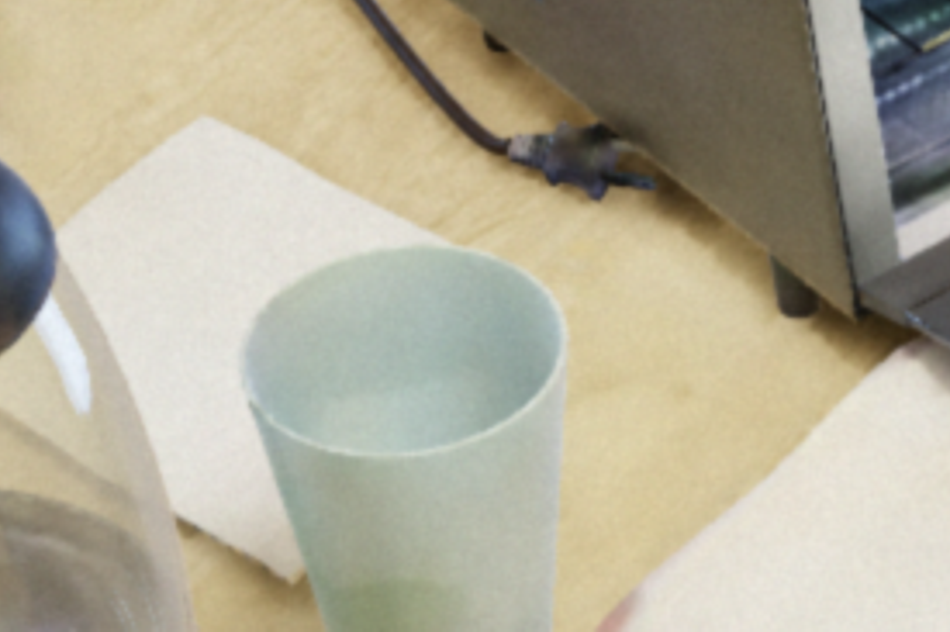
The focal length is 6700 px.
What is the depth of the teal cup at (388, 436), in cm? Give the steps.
True size ~ 8.2 cm
Edges: (259, 436), (563, 436)
Apparent size = 563 - 259 = 304 px
Distance = focal length * true size / apparent size = 6700 * 8.2 / 304 = 180.7 cm
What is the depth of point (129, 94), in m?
2.116
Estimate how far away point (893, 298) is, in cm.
195.1
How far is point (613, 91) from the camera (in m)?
2.032
